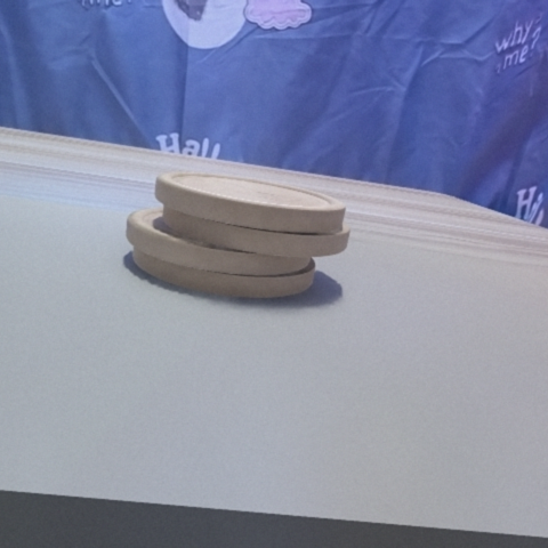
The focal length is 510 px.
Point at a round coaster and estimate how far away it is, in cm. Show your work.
Location: (220, 231)
Opposite edges: (167, 225), (348, 242)
Size in the image = √((348 - 167)² + (242 - 225)²) = 182 px
Actual size ≈ 7.0 cm
Depth = focal length · actual size / size in the image = 510 · 7.0 / 182 = 19.6 cm
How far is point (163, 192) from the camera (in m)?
0.19
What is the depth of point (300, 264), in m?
0.20
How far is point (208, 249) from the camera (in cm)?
18.2
